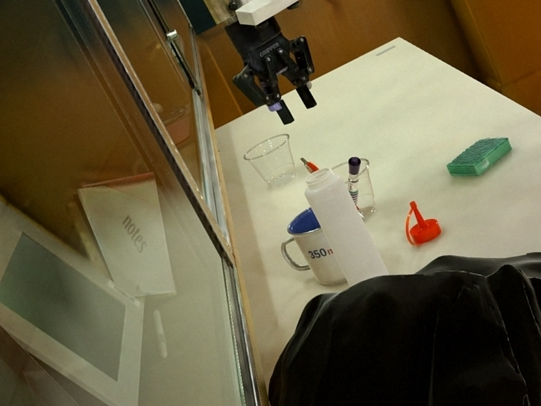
[request] Work out how far point (494, 184) is from the camera's viewpoint. Use metres.
[reply] 1.40m
[request] Can you measure the plastic cup @ (279, 157) to the white plastic bottle @ (334, 206)? Use metres.
[reply] 0.60m
[request] Compute the norm of the vector from the orange plastic cap @ (433, 228) to the green sponge @ (481, 151). Use metres.
[reply] 0.21m
[request] For this image, determine the depth of the plastic cup @ (279, 157). Use metres.
[reply] 1.83m
[request] Say which is nearer to the lens: the white plastic bottle @ (334, 206) or the green sponge @ (481, 151).
[reply] the white plastic bottle
[request] The orange plastic cap @ (433, 228) — depth? Use metres.
[reply] 1.33m
[request] what is the distance from camera to point (320, 139) minus the distance to point (296, 264)
Use metres.
[reply] 0.60m
